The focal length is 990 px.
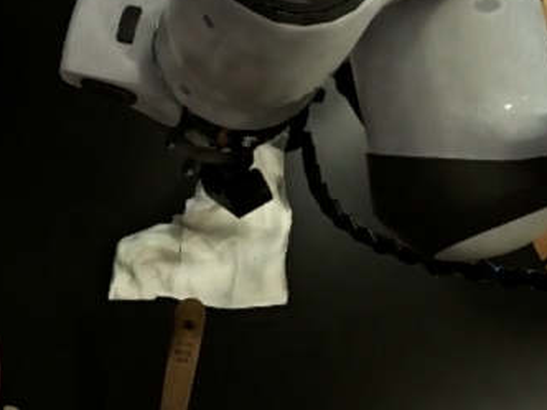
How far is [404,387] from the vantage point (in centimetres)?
87.5

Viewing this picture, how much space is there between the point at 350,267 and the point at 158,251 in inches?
6.90

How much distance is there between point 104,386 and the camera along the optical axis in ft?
2.76

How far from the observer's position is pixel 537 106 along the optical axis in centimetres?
42.5

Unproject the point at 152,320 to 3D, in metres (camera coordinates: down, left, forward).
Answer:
(0.100, 0.104, 0.865)

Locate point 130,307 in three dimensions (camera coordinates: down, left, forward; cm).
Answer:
(8.8, 12.3, 86.6)

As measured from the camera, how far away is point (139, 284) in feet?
2.83

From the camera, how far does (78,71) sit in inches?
20.17

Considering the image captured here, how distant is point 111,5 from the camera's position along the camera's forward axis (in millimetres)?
519

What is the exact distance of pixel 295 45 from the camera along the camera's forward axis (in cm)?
39.4

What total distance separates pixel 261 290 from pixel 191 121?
0.37 m

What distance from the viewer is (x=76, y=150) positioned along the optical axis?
2.971 feet

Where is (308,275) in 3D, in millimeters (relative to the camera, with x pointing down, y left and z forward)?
(64, -32, 897)

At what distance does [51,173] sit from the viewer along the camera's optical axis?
895 mm
